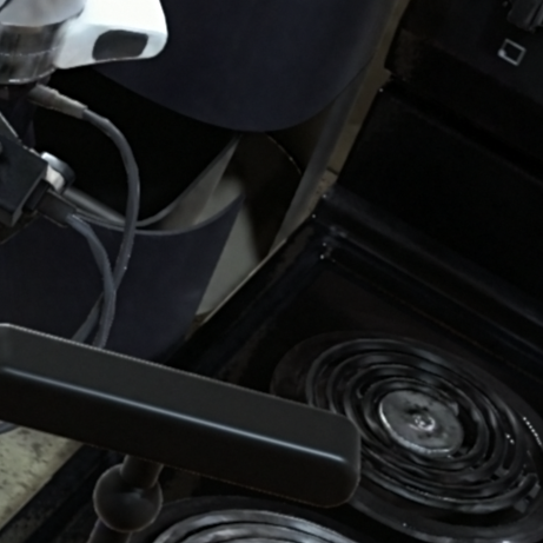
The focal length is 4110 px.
Is the camera more than 4 feet away from the surface at (525, 326)? Yes or no?
Answer:
yes
depth check: the surface at (88, 73) vs the surface at (27, 106), which is farther
Answer:
surface at (88, 73)
Can you tell me whether the surface at (366, 171) or the surface at (38, 350) is closer to the camera?
Answer:
surface at (38, 350)
How far is it from the surface at (525, 326) over to the surface at (38, 350)? (in feet) No need to be exact. Just the number.
Answer:
3
Given the surface at (262, 144) and the surface at (66, 320), return the one farther from the camera.
Answer:
surface at (262, 144)
What's the length of the vector from the surface at (262, 144) to the surface at (27, 106)? (in feet) No need to be exact. Just the number.
Answer:
2
